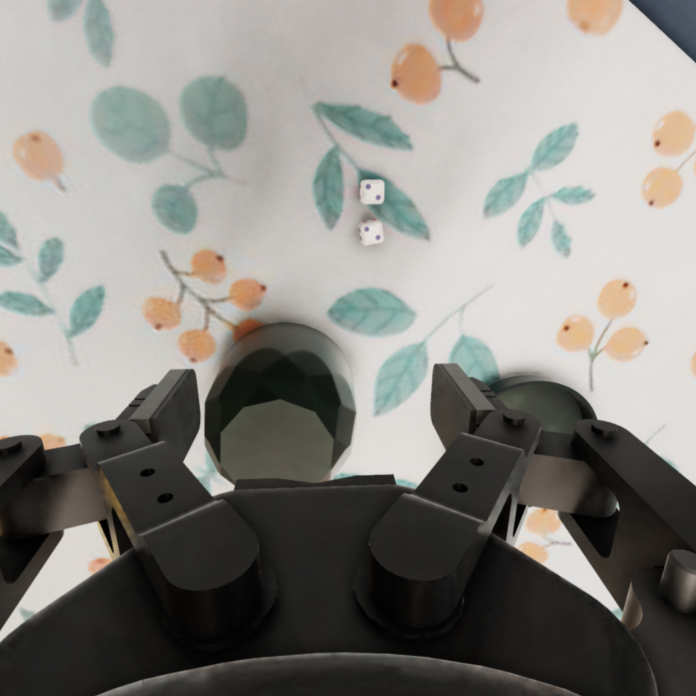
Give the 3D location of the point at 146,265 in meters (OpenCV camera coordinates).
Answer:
(-0.103, -0.042, 0.226)

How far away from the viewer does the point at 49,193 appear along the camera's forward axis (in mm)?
212

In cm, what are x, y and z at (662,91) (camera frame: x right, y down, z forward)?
(14.8, -12.1, 21.4)

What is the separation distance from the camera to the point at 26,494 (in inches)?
3.65

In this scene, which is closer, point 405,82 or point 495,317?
point 405,82

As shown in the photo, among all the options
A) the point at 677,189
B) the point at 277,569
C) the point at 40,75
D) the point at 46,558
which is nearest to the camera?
the point at 277,569

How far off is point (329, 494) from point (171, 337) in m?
0.185

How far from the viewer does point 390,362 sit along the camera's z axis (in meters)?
0.253

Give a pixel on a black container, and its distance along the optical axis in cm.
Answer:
[297, 409], 18.5 cm

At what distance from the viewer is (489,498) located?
72 mm

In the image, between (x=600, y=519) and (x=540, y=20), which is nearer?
(x=600, y=519)

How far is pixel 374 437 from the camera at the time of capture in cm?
26.9

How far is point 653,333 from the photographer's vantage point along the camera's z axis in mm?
259

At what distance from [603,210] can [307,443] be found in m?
0.190

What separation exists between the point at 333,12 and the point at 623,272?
0.194 meters

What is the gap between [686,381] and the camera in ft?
0.887

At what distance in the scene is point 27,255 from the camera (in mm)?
220
